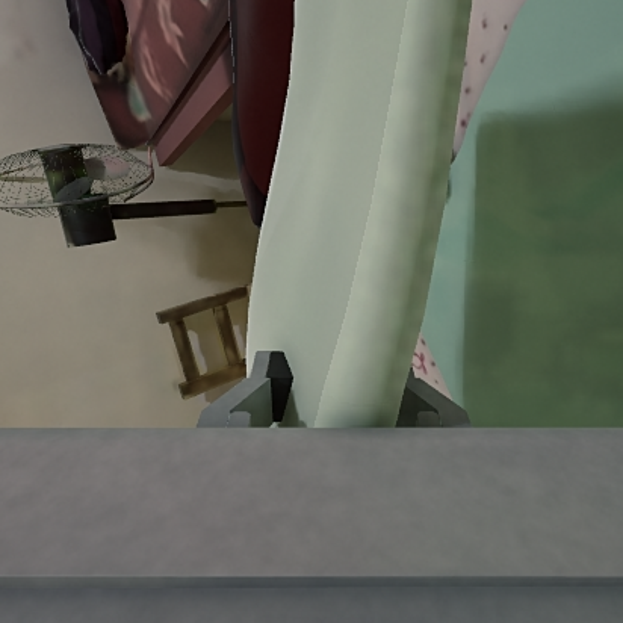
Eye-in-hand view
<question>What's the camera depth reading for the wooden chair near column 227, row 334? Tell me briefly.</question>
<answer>Around 67.4 inches.</answer>
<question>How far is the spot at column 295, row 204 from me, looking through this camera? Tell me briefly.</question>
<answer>Estimated at 7.0 inches.</answer>
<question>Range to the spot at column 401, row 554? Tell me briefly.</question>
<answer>3.5 inches.</answer>
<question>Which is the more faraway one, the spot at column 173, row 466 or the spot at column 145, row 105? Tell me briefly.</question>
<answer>The farther one is the spot at column 145, row 105.</answer>
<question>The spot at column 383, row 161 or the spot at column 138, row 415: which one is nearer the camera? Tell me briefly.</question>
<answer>The spot at column 383, row 161, it seems.</answer>
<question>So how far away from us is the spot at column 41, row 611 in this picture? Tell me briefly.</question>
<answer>It's about 3.4 inches away.</answer>
